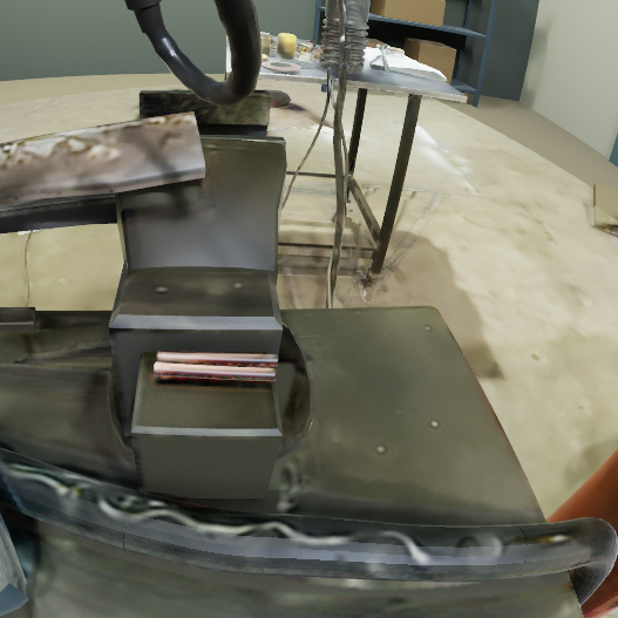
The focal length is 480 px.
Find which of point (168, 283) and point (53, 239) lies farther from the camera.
point (53, 239)
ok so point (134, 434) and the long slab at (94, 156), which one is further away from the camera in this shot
long slab at (94, 156)
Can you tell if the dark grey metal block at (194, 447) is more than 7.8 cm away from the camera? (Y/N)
Y
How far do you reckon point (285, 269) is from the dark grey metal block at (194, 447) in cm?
167.7
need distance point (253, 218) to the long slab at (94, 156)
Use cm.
8.3
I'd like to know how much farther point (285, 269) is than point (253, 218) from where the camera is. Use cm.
161.6
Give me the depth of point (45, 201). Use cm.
23.5
